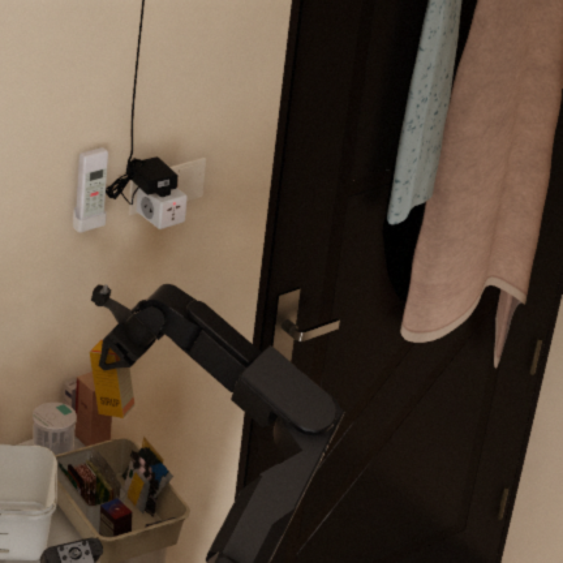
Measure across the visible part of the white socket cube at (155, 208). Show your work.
Actual size ≈ 9.1 cm
Edge pixels: (137, 209), (186, 207)
Size in the image = √((186 − 137)² + (209 − 207)²) = 49 px
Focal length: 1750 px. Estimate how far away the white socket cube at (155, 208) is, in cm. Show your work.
Depth = focal length × actual size / size in the image = 1750 × 9.1 / 49 = 325.0 cm
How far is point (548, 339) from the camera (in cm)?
413.9
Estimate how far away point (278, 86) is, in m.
3.210
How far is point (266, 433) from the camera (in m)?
3.713
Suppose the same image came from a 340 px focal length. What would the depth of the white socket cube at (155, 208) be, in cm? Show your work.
Depth = focal length × actual size / size in the image = 340 × 9.1 / 49 = 63.1 cm
